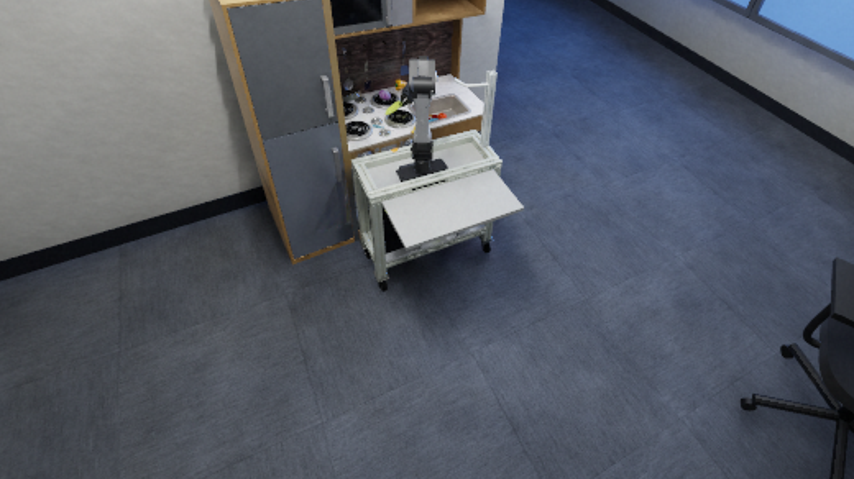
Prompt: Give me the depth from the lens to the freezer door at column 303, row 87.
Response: 1.72 meters.

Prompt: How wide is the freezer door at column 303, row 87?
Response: 0.28 meters.

